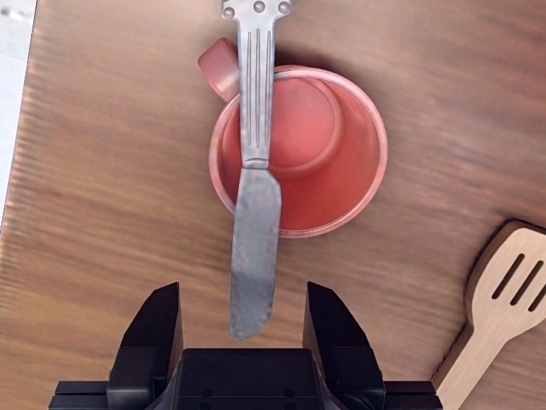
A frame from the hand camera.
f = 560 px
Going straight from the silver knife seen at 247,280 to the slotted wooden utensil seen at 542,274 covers 5.3 in.
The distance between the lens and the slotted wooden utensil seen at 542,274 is 9.8 in.
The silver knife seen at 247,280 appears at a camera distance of 7.9 in.
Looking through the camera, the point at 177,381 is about 4.1 in away.
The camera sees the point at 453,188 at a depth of 9.5 in.
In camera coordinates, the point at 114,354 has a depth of 10.5 in.
